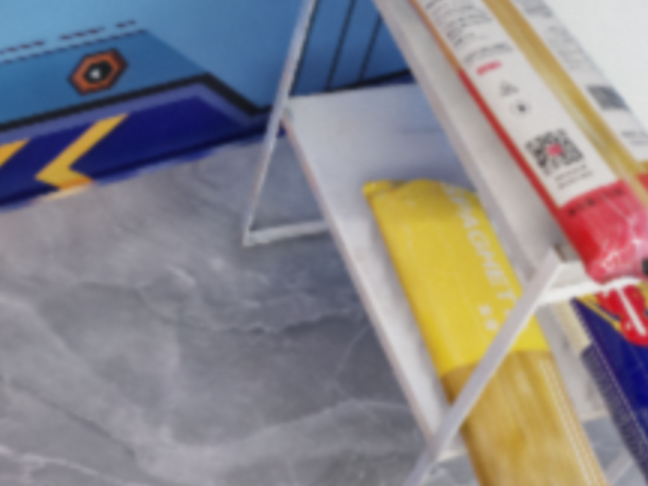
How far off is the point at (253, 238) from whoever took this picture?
100.7 centimeters

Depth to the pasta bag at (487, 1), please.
67.1 centimeters

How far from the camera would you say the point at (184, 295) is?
96.5 centimeters

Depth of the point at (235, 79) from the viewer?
102.7 centimeters

